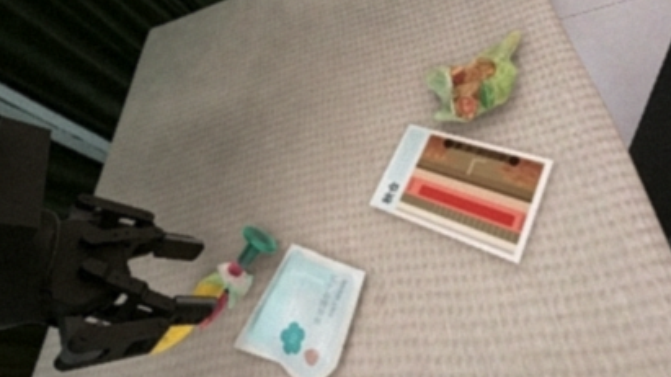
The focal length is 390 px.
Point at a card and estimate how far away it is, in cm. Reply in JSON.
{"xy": [480, 199], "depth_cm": 33.3}
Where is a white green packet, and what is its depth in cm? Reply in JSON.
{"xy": [306, 309], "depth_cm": 32.8}
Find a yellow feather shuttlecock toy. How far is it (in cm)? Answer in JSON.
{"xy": [231, 278], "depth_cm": 35.3}
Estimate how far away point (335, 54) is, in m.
0.489
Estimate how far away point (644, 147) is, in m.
0.541
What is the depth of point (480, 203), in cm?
33.2
